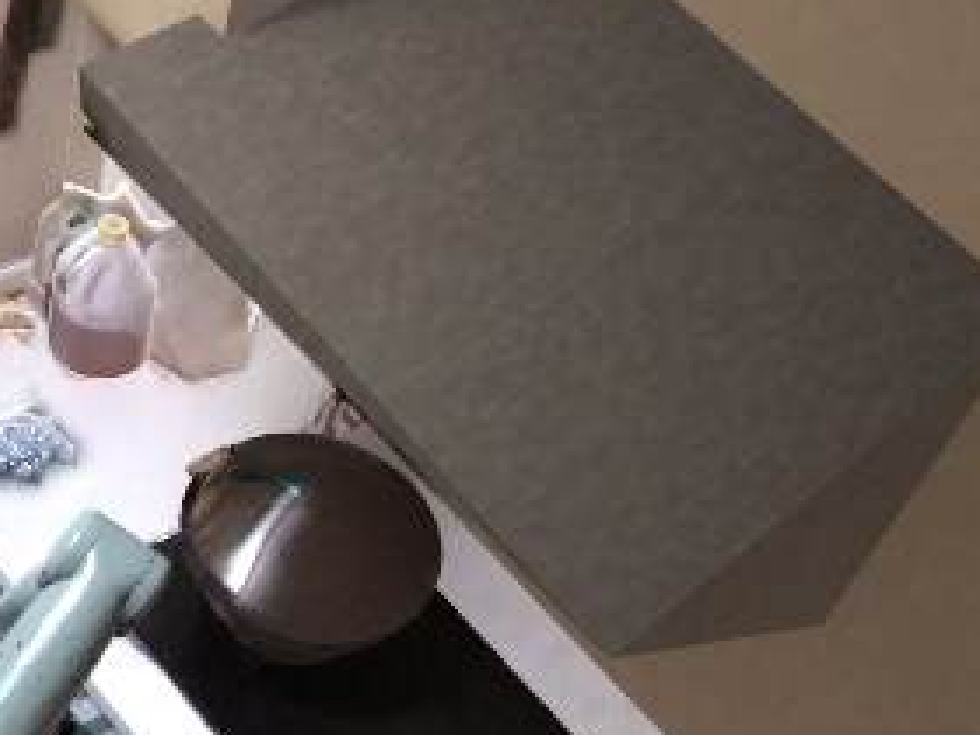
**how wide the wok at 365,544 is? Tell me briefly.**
Edge to edge, the wok at 365,544 spans 1.2ft.

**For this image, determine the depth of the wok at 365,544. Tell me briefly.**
In this image, the depth of the wok at 365,544 is roughly 7.7ft.

